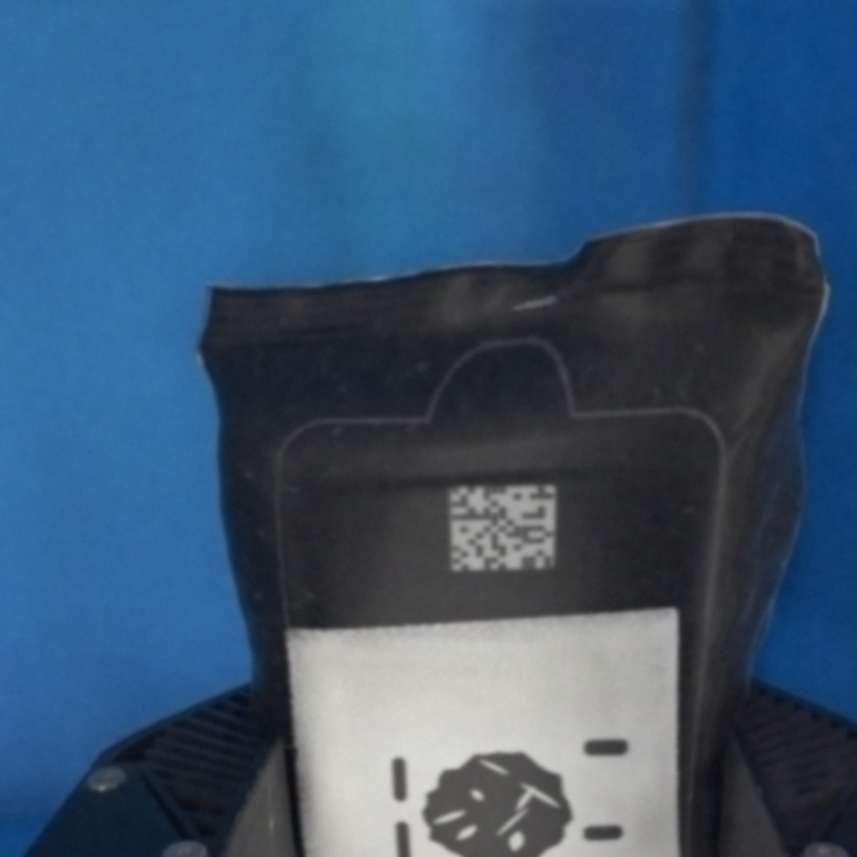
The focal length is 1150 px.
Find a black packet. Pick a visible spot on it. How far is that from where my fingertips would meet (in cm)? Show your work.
Where the fingertips would meet: pixel (507, 711), depth ≈ 20.9 cm
Black packet: pixel (456, 691), depth ≈ 16.1 cm
Forward = object depth − fingertip depth = 16.1 − 20.9 = -4.8 cm
Right of the fingertips ≈ -0.7 cm
Down from the fingertips ≈ -1.4 cm
Total distance = √(forward² + right² + down²) = √((-4.8)² + (-0.7)² + (-1.4)²) = 5.0 cm
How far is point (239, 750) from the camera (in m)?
0.165
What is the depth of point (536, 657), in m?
0.159
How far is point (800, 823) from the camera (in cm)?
14.5
